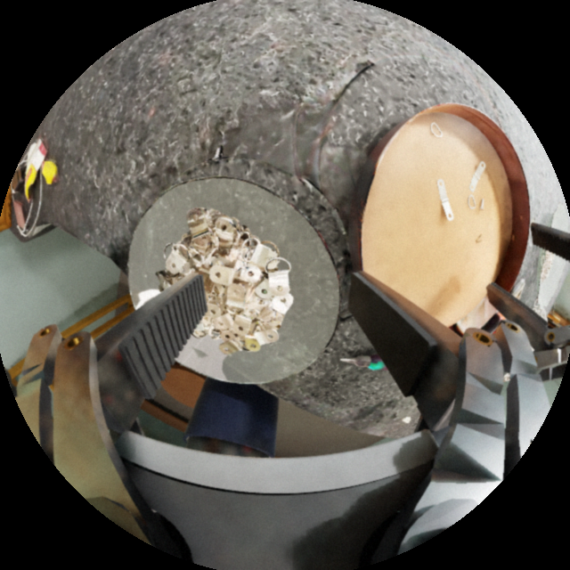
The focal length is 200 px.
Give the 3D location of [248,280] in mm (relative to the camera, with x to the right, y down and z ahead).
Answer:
(-27, -3, 148)

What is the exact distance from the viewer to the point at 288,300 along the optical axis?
0.15 metres

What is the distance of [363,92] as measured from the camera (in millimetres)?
95

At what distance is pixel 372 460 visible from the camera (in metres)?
0.02

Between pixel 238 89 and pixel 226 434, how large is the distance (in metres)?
0.42

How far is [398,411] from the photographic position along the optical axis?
265 millimetres

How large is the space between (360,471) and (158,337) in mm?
62

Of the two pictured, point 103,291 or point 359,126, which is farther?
point 103,291

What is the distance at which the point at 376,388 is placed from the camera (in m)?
0.23

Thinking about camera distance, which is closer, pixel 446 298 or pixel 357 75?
pixel 357 75

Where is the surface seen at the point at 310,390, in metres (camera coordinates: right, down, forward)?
(0.032, 0.135, 0.232)

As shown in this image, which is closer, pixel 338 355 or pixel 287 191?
pixel 287 191

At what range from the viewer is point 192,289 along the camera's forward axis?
3.26 inches

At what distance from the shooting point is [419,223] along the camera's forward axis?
135 mm

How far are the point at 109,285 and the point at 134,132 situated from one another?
1.27 meters

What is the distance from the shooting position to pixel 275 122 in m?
0.11

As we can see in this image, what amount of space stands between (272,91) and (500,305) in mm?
235
